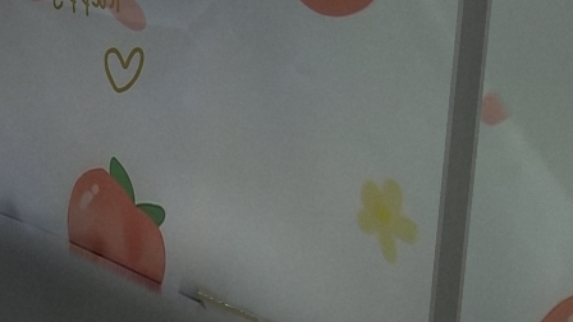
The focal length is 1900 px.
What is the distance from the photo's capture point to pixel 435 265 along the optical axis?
143.1 centimetres

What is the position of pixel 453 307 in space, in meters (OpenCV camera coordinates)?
(0.126, 0.110, 1.433)

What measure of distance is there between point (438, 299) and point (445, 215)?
0.068 metres

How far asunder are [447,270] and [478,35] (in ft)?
0.597

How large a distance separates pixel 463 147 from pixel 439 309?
0.426ft

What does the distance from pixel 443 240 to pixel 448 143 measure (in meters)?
0.075

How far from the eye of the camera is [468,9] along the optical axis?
1363 millimetres

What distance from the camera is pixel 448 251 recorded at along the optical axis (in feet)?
4.654

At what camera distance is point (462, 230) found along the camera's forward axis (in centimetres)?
141.5

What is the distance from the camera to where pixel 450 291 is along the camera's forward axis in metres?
1.428

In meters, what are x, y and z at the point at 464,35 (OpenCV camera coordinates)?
(0.129, -0.091, 1.369)

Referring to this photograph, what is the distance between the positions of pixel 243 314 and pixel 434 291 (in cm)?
45.1

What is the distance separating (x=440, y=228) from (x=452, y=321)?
0.243 ft

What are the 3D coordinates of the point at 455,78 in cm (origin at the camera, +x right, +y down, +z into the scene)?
(12.3, -6.0, 138.1)

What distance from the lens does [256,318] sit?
1.845 metres

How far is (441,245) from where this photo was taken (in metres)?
1.420

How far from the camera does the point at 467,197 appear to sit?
1407mm

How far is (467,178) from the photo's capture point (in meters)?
1.402
